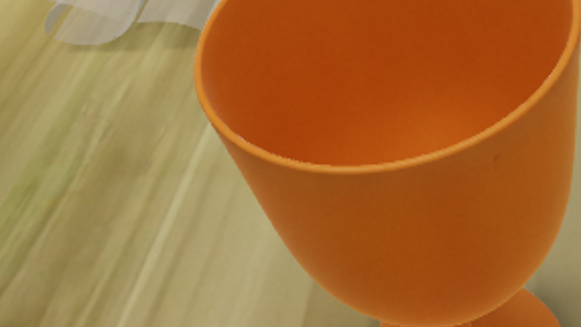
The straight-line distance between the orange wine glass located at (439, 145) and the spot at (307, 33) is 0.059 meters.
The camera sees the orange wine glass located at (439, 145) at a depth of 0.227 meters.
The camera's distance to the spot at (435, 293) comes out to 0.163 meters.
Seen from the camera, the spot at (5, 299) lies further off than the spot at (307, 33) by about 0.167 meters.
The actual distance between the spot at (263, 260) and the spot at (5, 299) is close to 0.122 meters.
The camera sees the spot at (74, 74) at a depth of 0.463 meters.
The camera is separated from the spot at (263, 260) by 0.335 meters.
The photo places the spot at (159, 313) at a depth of 0.334 meters.
